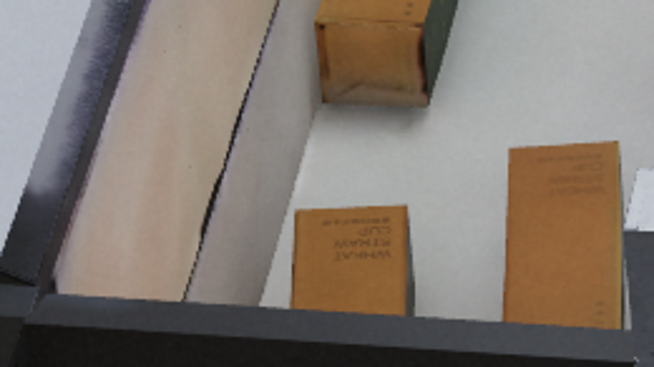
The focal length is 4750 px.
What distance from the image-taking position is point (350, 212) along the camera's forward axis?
2761mm

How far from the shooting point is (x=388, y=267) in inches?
107.10

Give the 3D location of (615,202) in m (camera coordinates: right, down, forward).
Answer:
(0.167, 0.011, 2.749)

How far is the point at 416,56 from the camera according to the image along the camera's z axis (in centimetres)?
290.6

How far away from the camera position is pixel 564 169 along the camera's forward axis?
2776 mm

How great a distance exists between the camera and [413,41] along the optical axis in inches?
114.11

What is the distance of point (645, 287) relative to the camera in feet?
6.883

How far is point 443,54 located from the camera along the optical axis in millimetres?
2968

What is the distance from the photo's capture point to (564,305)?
2683 mm

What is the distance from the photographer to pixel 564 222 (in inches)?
107.85
